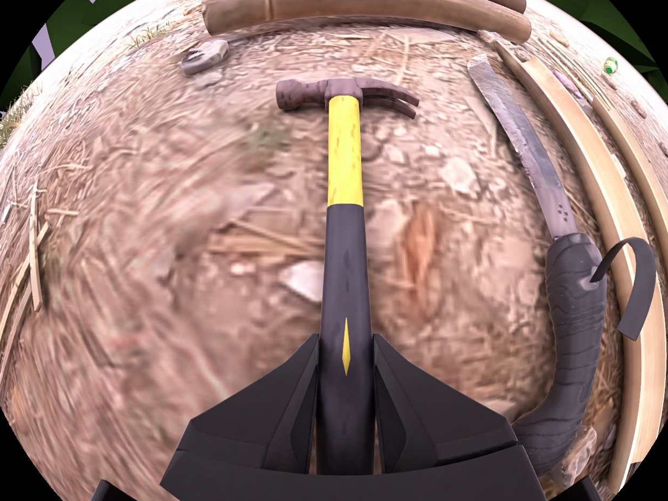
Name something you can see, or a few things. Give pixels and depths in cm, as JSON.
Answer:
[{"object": "pale bamboo half pole", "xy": [611, 203], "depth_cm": 14.2}, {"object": "grey stone", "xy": [205, 52], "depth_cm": 21.8}, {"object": "machete", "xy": [569, 303], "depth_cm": 9.6}, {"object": "hammer", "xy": [344, 413], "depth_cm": 8.8}]

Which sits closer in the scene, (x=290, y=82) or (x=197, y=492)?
(x=197, y=492)

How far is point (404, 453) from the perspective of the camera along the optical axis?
0.050 meters

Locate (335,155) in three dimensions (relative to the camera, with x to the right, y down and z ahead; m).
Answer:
(0.001, -0.055, 0.139)

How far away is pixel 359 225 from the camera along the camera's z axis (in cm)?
12.2

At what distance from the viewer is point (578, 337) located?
86 millimetres

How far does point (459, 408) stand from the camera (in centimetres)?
4.5

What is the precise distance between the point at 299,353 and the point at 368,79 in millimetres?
192

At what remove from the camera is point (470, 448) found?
32 mm

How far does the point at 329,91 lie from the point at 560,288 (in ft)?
0.650

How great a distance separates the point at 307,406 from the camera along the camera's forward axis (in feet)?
0.286

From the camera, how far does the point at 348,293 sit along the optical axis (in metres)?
0.109

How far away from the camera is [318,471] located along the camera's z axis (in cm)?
8.0

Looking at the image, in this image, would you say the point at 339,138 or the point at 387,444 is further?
the point at 339,138

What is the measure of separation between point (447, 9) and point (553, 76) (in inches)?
7.08

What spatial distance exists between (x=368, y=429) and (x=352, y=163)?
5.21 inches

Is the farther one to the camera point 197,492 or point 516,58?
point 516,58

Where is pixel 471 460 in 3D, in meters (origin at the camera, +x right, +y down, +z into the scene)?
(0.024, 0.037, 0.030)
